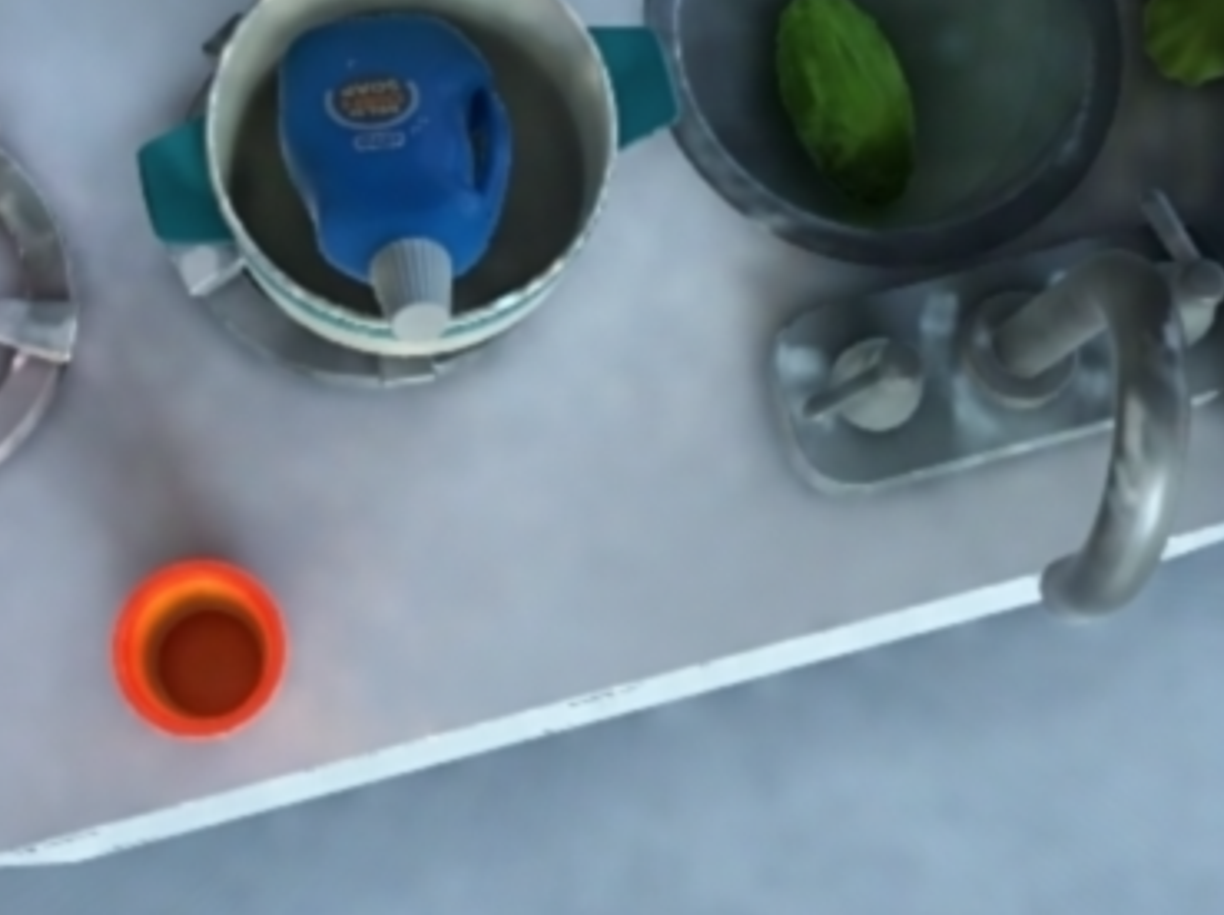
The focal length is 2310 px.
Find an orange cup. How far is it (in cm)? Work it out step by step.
Position in the image: (233, 658)
Edges: (199, 561), (199, 739)
Span in pixels = 739 − 561 = 178 px
True span ≈ 5.1 cm
Distance = focal length × true span / span in pixels = 2310 × 5.1 / 178 = 66.2 cm
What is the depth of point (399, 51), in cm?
72.1
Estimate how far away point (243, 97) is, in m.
0.742
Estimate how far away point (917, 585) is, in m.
0.746
